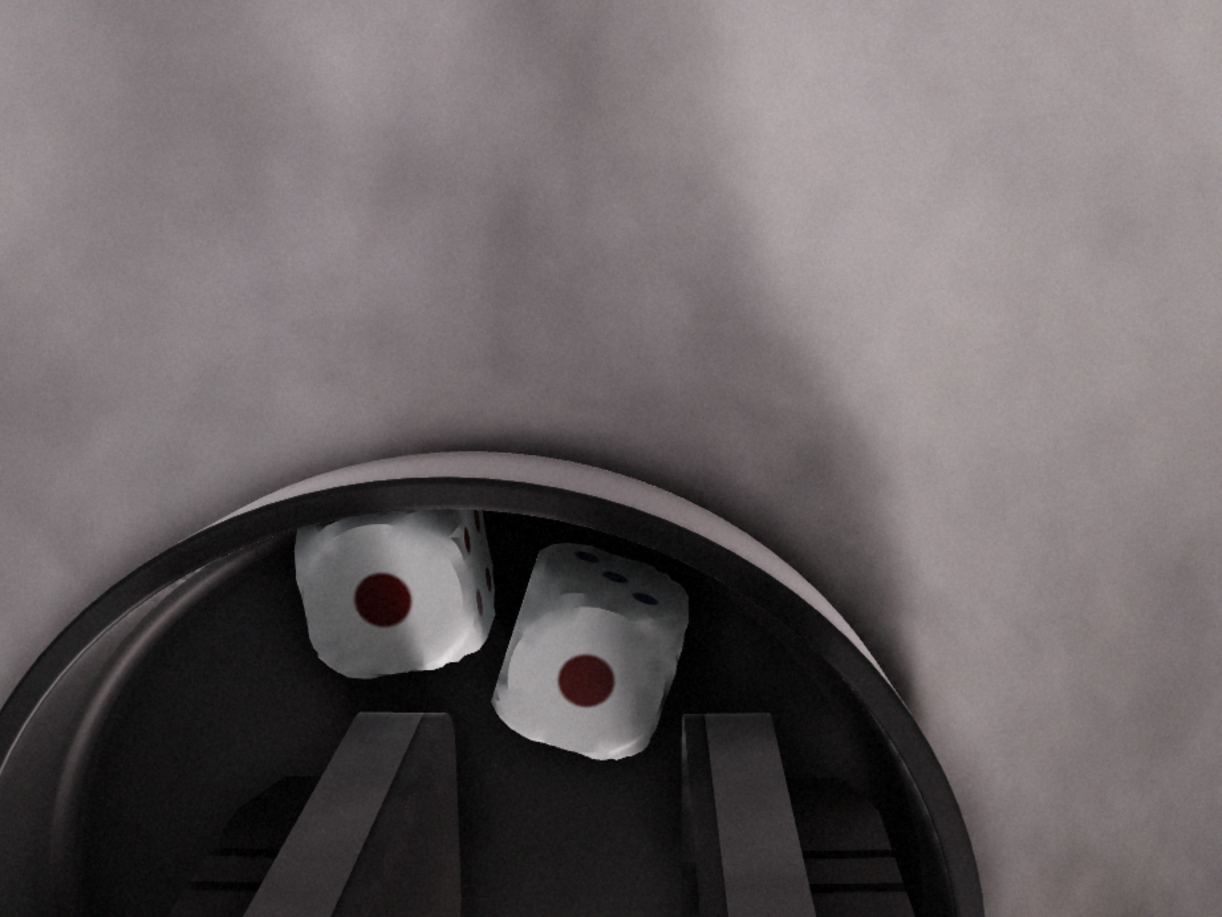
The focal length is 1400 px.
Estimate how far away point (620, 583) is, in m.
0.107
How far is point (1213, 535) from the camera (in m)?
0.115
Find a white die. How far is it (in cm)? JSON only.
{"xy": [441, 575], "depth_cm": 10.2}
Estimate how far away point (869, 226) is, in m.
0.108
